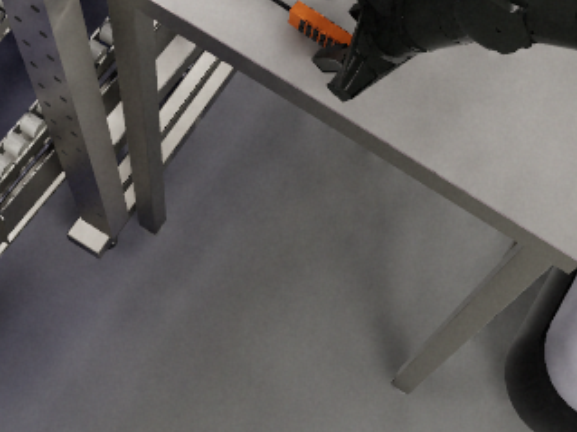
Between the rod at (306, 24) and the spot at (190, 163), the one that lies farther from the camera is the spot at (190, 163).
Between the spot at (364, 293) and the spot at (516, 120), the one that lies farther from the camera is the spot at (364, 293).
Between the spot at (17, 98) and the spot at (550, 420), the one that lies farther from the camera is the spot at (17, 98).
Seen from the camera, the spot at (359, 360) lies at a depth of 6 ft.
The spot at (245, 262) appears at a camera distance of 6 ft.
